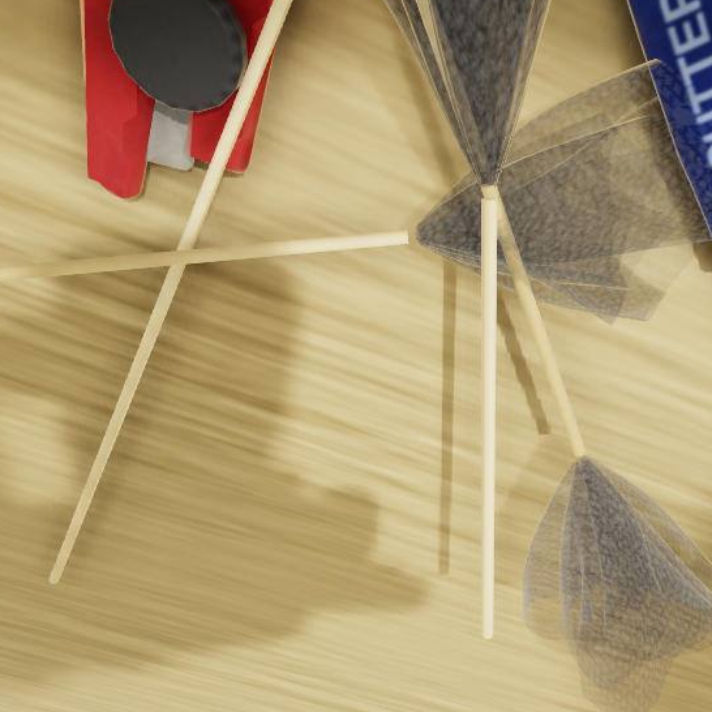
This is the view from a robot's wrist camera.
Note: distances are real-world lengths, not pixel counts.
Query: How far is point (x=155, y=327) from point (x=483, y=402)?
Result: 7.1 centimeters
Query: What distance is point (x=652, y=29) from the camera at?
Result: 10.8 centimeters
Query: the depth at point (x=155, y=327)?
Result: 15.2 centimeters
Query: From this vantage point, how far off is point (x=483, y=402)?
Result: 13.9 centimeters
Query: Depth to point (x=646, y=13), please.
Result: 10.7 centimeters
Query: Please tell me the depth of point (x=278, y=17) as seen from the camera.
Result: 11.0 centimeters
Query: Looking at this photo, what's the depth of point (x=149, y=12)?
Result: 11.2 centimeters
Query: Estimate depth: point (x=251, y=38).
Result: 11.7 centimeters
